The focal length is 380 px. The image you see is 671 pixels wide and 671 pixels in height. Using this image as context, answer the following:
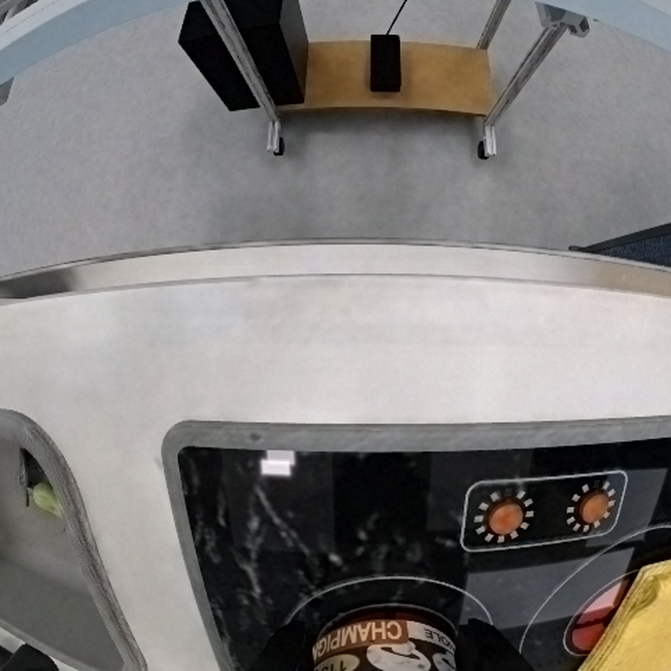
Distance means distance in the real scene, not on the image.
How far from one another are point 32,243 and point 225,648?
1.180m

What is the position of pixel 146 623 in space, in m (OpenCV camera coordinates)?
(-0.098, 0.137, 0.135)

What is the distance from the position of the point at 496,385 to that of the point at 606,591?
0.116 meters

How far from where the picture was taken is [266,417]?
0.121 metres

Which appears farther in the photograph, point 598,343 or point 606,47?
point 606,47

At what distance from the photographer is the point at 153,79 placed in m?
0.795

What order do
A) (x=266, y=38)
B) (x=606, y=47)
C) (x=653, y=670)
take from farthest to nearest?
(x=606, y=47) → (x=266, y=38) → (x=653, y=670)

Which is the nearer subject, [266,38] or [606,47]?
[266,38]

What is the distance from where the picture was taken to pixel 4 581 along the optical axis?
0.605 feet

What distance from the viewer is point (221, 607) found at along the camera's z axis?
0.125m

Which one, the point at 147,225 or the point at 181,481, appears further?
the point at 147,225

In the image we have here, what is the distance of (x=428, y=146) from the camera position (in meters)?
0.755

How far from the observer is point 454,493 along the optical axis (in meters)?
0.113

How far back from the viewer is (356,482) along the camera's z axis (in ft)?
0.380

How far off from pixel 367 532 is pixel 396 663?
0.048 metres

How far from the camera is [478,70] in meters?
0.647

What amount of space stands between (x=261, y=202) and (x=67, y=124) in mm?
719

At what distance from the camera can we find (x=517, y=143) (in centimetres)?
73.5

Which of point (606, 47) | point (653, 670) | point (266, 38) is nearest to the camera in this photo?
point (653, 670)

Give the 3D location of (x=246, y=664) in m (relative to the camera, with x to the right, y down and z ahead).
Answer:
(-0.045, 0.150, 0.127)

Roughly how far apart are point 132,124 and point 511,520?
1106 mm

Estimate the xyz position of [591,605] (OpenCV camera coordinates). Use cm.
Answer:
(11.2, 11.7, 11.2)

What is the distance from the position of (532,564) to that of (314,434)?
9.8cm
